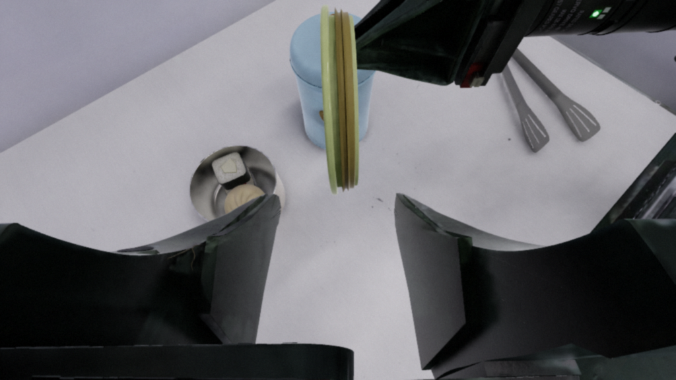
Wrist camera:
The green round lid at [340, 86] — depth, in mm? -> about 138mm
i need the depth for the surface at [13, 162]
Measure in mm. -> about 472mm
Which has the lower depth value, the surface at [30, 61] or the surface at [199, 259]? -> the surface at [199, 259]
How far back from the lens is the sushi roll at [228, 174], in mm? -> about 397mm
